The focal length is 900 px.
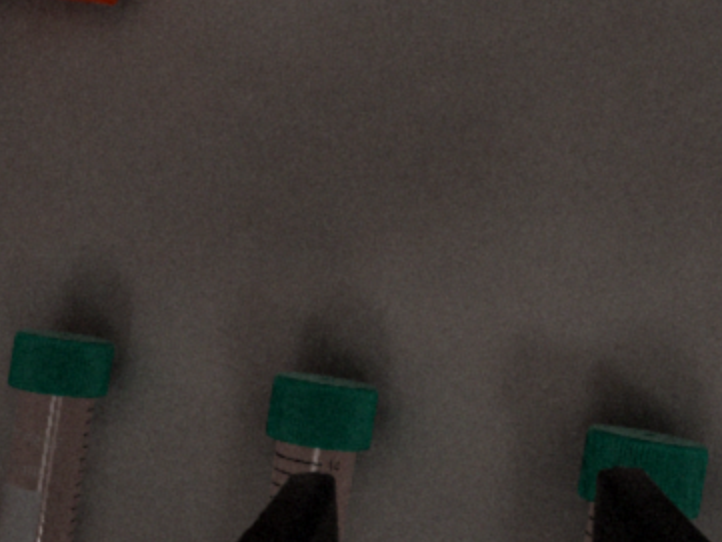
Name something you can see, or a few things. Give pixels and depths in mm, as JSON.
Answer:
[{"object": "test tube", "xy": [55, 427], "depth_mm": 212}]

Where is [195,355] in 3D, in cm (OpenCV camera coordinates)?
(-3.9, 2.1, 21.9)

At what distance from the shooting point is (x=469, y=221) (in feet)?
0.636

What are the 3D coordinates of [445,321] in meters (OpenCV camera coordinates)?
(0.018, 0.011, 0.193)

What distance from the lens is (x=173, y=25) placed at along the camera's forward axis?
0.234m

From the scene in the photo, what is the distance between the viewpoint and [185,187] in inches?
8.91

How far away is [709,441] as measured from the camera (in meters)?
0.166

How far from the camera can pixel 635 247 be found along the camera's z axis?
178 mm

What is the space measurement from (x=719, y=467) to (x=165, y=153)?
14.9cm

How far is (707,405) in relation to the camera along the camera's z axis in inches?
6.60

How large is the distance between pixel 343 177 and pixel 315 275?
23 millimetres

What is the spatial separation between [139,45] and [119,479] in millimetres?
109

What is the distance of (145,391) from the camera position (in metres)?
0.224

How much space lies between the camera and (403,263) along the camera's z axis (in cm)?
19.9
